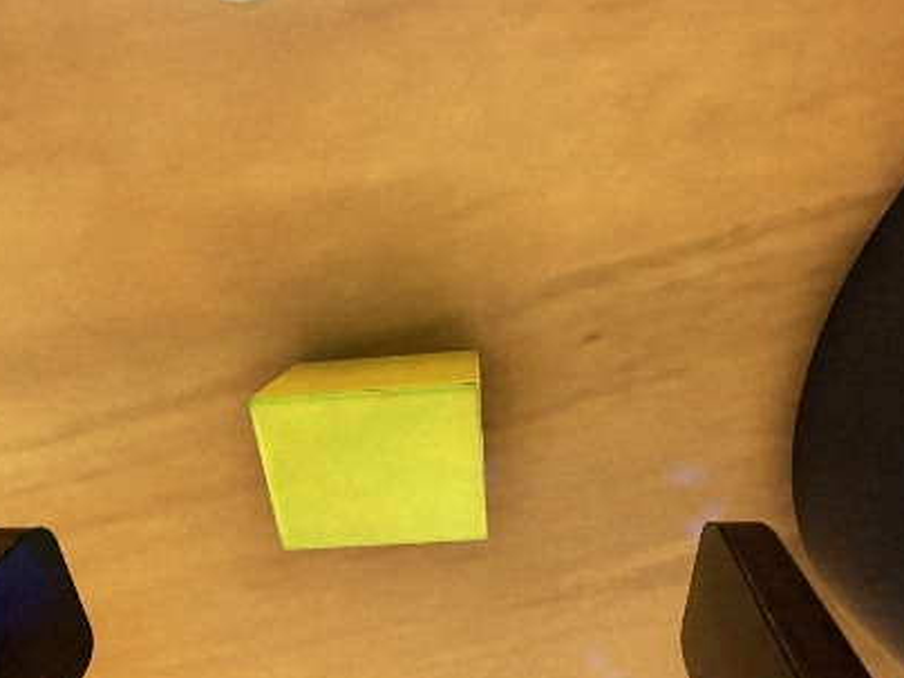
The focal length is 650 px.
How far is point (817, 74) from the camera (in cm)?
10.0
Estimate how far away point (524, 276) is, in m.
0.115
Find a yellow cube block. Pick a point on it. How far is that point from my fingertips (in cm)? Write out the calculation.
Where the fingertips would meet: pixel (392, 534), depth ≈ 8.7 cm
Yellow cube block: pixel (343, 430), depth ≈ 9.7 cm
Forward = object depth - fingertip depth = 9.7 - 8.7 = 1.0 cm
Right of the fingertips ≈ -0.9 cm
Down from the fingertips ≈ -1.4 cm
Straight-line distance = √(forward² + right² + down²) = √(1.0² + (-0.9)² + (-1.4)²) = 1.9 cm
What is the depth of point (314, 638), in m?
0.156
